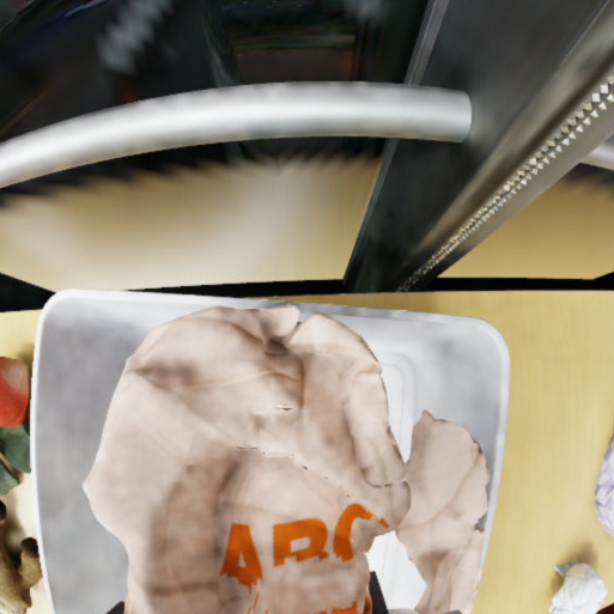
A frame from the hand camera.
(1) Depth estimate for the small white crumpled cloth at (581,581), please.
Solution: The small white crumpled cloth at (581,581) sits 251 millimeters from the camera.
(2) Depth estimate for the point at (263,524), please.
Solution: The point at (263,524) sits 116 millimeters from the camera.
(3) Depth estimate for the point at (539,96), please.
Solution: The point at (539,96) sits 125 millimeters from the camera.
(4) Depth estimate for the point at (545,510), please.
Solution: The point at (545,510) sits 316 millimeters from the camera.
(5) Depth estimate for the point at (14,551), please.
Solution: The point at (14,551) sits 306 millimeters from the camera.
